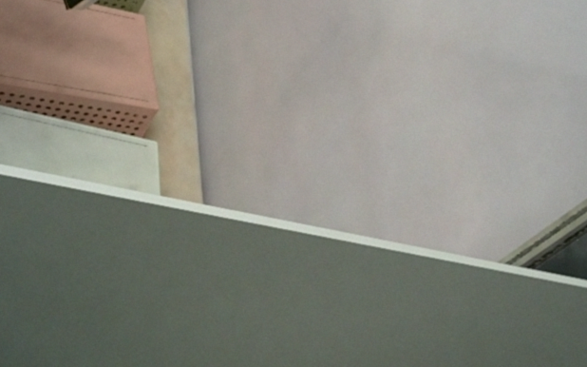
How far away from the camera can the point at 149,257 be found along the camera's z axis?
541 mm

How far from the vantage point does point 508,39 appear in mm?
1179

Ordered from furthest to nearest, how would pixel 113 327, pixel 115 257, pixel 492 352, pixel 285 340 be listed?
pixel 492 352
pixel 285 340
pixel 113 327
pixel 115 257

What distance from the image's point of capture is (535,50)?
1.136 meters

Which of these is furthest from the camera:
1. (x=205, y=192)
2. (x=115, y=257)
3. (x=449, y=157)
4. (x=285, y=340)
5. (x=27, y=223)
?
(x=205, y=192)

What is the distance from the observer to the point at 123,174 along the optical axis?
5.214 ft

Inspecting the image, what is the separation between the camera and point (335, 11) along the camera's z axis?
60.11 inches

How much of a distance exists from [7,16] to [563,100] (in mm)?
903

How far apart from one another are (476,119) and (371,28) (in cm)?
28.8

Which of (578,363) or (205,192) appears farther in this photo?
(205,192)

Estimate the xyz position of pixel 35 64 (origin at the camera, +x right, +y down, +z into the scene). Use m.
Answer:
(-0.375, -0.174, 1.616)

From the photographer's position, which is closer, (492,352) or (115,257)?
(115,257)

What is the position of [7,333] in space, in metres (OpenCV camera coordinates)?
(-0.152, 0.080, 0.591)

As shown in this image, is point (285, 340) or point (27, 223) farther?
point (285, 340)

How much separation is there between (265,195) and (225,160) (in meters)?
0.166

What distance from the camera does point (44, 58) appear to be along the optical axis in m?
1.631

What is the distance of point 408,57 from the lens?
1344mm

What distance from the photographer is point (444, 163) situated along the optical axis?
123.4cm

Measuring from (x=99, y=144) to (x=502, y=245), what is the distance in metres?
0.702

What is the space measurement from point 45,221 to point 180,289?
96 millimetres

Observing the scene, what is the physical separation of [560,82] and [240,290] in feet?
2.004

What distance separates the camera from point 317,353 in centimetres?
66.2

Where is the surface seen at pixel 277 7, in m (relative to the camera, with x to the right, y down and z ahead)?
(-0.024, -0.272, 1.687)
